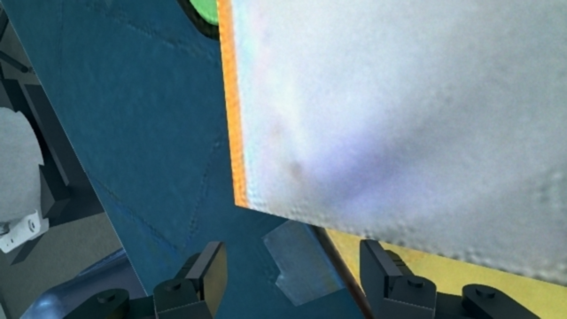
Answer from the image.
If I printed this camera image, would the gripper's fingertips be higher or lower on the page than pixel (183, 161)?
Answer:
lower
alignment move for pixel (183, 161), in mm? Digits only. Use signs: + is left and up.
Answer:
[87, 30]
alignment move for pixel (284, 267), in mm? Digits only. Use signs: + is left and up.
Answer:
[5, -36]
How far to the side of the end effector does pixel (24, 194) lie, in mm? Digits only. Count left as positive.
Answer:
298
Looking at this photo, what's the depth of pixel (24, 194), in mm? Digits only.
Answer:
362
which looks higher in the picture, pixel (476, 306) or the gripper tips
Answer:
the gripper tips
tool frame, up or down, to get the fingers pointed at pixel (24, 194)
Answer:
down
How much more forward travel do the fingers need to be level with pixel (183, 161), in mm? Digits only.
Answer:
116
